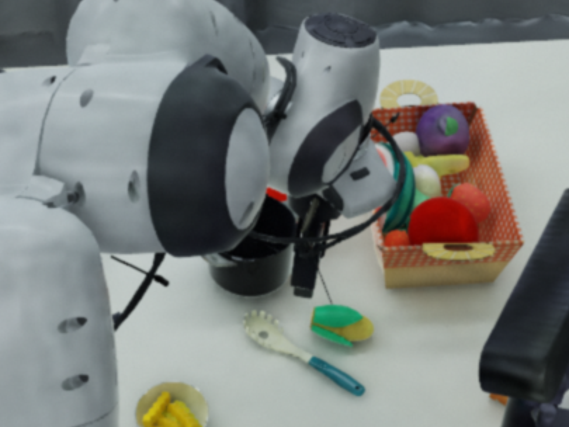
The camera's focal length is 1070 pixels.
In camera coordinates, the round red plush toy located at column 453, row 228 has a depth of 4.3 ft.
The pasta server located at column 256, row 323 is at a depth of 4.3 ft.
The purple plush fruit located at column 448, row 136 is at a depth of 4.7 ft.
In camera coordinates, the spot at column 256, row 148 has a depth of 1.9 ft.
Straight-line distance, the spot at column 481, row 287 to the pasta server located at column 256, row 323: 1.0 ft.
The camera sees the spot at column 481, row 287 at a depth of 4.5 ft.
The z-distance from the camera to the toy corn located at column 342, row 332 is 4.2 ft.
